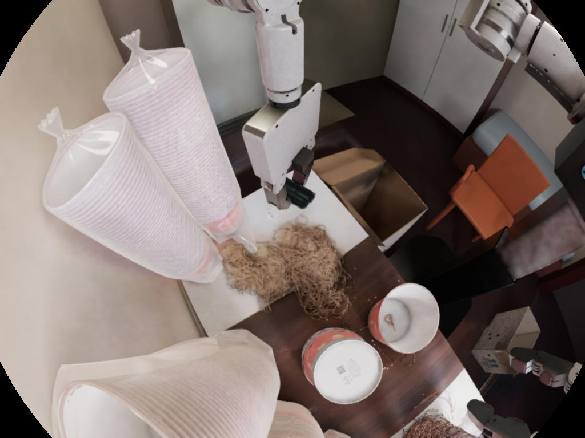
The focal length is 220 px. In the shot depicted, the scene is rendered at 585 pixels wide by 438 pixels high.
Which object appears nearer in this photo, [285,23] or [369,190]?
[285,23]

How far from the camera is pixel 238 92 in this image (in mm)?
1517

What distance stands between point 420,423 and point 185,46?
2054 mm

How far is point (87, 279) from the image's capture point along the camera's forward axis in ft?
0.75

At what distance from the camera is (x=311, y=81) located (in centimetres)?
30.6

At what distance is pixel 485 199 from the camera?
0.96 meters

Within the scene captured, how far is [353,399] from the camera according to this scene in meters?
0.31

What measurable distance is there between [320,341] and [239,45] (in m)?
1.70

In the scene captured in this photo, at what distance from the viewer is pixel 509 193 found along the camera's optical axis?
2.899 feet

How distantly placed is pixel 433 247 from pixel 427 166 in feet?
2.94

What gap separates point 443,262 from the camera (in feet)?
3.16

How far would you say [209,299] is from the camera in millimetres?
585

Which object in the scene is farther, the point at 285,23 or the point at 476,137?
the point at 476,137

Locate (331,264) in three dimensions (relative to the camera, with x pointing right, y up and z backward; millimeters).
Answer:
(106, -123, -591)

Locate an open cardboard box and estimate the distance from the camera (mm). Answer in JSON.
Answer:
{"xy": [520, 327], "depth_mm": 807}

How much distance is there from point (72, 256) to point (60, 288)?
0.220 ft

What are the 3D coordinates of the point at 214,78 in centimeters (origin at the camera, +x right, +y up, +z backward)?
(-55.3, 99.4, -130.8)

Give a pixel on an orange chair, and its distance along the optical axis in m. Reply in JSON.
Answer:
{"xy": [499, 194], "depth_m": 0.954}

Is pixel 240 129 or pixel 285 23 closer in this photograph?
pixel 285 23
